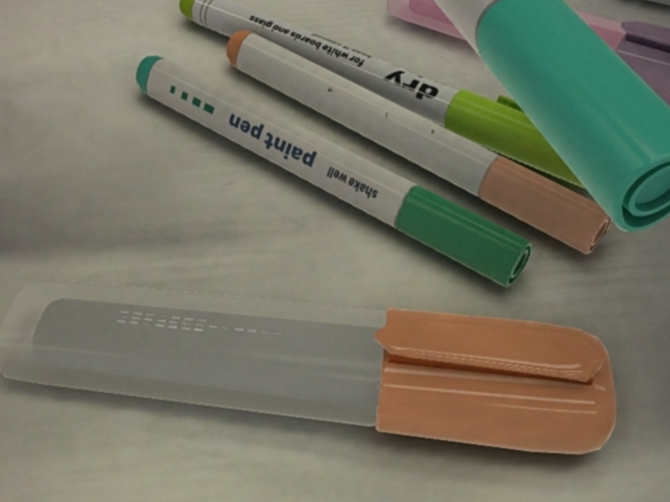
Where along the depth axis is the salmon pink capped pen at (457,163), counting from the camera (centimeters)? Leave out the unit. -> 20.3
Where along the depth axis is the teal cap at (626,151), counting from the camera (centimeters)? Leave out the unit. -> 7.9
Where along the depth axis is the salmon cap at (544,204), counting from the camera (centimeters)? Leave out the unit. -> 19.2
